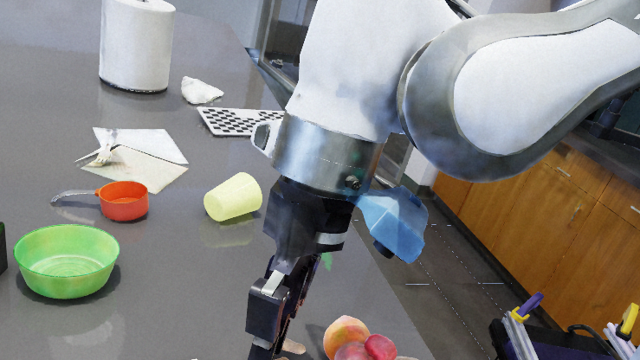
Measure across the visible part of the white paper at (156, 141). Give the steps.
True size ≈ 13.4 cm
Opposite edges: (120, 129), (179, 149)
Size in pixels = √((179 - 120)² + (149 - 129)²) = 62 px
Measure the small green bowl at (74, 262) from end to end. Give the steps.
True size ≈ 12.0 cm
Opposite edges: (17, 261), (115, 261)
Size in pixels = 115 - 17 = 98 px
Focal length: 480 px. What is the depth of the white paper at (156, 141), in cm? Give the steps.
Depth = focal length · true size / size in pixels = 480 · 13.4 / 62 = 103.7 cm
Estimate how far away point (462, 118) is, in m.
0.28
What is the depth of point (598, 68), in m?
0.28
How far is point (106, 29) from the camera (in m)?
1.19
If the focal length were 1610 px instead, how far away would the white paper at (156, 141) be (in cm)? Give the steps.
Depth = focal length · true size / size in pixels = 1610 · 13.4 / 62 = 348.0 cm
